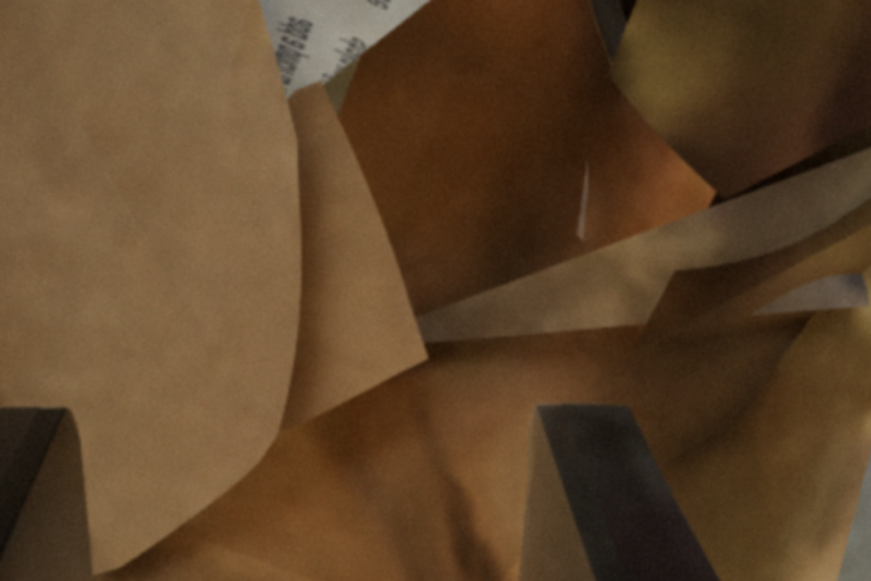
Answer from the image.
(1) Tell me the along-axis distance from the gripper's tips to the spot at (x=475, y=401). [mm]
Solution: about 205 mm
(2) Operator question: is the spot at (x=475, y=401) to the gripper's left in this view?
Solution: no
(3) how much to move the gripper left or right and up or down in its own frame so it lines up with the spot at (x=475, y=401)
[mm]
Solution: right: 37 mm / down: 80 mm
